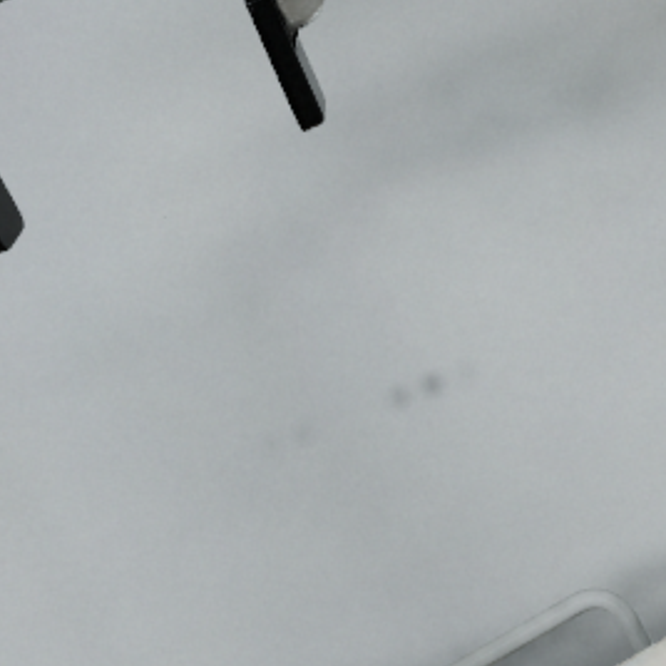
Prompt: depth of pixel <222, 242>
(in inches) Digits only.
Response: 29

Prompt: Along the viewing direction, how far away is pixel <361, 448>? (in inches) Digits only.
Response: 27

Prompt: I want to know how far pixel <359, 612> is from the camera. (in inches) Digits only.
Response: 26

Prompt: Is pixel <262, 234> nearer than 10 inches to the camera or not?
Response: nope

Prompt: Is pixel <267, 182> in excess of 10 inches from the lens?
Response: yep

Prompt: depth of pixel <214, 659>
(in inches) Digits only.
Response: 27

